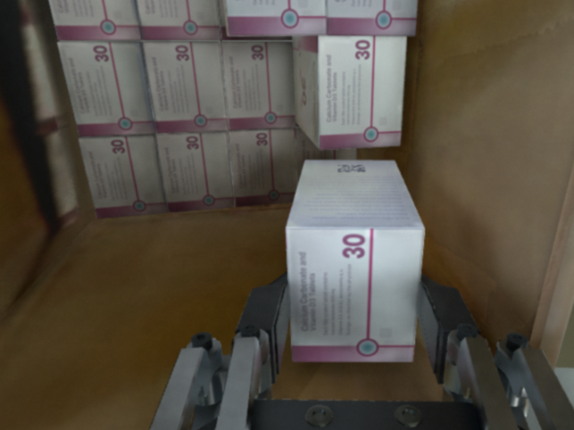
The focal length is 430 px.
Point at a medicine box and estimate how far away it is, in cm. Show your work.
Position in the image: (362, 107)
Edge pixels: (349, 35), (349, 148)
Apparent span = 148 − 35 = 113 px
Real span ≈ 6.1 cm
Depth = focal length × real span / apparent span = 430 × 6.1 / 113 = 23.2 cm
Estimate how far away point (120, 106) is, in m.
0.301
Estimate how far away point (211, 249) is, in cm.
29.1
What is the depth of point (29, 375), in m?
0.174
